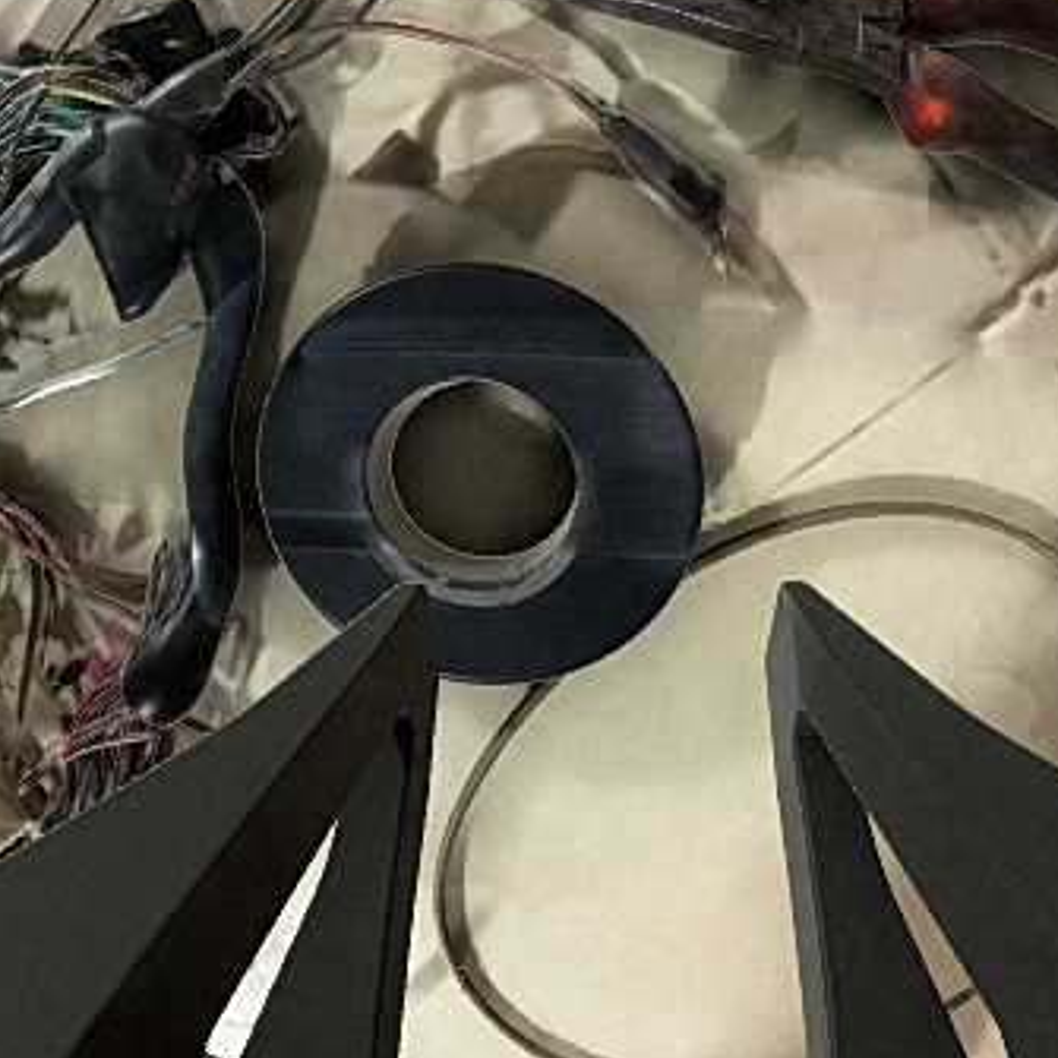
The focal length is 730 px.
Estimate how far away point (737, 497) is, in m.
0.13
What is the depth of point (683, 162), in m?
0.12
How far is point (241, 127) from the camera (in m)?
0.12
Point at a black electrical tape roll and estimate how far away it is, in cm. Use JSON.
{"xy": [307, 481], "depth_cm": 11.4}
